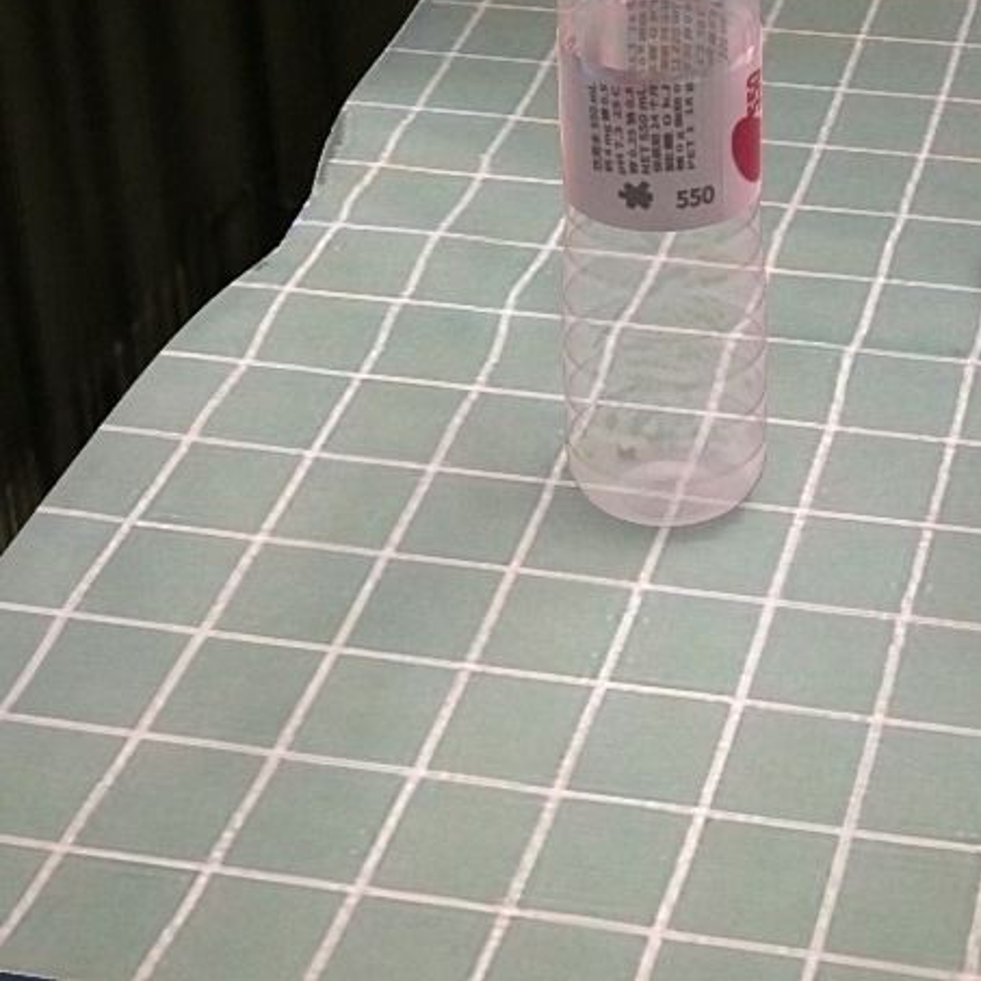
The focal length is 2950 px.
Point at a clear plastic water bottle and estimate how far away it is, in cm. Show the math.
Pixel: (685, 377)
Endpoints: (563, 234), (761, 231)
Apparent size = sqrt((761 - 563)^2 + (234 - 231)^2) = 198 px
Real size: about 5.6 cm
Depth = focal length * real size / apparent size = 2950 * 5.6 / 198 = 83.4 cm
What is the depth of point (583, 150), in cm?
80.8
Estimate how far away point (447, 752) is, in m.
0.79
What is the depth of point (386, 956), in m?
0.72
